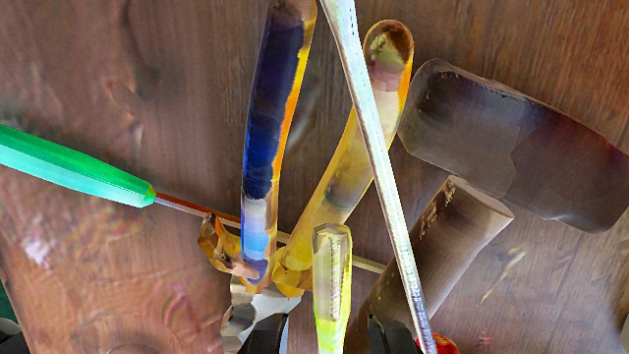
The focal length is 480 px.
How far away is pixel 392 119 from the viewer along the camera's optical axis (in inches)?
6.32

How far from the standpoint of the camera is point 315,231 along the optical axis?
0.178m

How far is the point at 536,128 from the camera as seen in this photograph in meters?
0.157

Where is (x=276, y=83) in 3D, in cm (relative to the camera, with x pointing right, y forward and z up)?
(-1.2, 15.2, 3.0)

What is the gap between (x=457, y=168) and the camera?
165 millimetres

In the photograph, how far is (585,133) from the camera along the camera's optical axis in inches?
6.27

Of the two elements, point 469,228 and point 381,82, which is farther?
point 469,228

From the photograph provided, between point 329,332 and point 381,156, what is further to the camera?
point 329,332

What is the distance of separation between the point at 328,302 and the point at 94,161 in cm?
11.0

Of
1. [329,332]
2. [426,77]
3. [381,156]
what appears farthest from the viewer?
[329,332]

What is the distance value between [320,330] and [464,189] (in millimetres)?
78

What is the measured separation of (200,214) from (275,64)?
86mm

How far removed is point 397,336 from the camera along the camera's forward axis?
132 millimetres

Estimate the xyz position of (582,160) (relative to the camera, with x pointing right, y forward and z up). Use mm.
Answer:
(90, 163, 5)

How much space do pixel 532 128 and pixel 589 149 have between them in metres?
0.022

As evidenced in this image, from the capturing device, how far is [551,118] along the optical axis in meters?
0.156

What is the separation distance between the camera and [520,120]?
156 mm
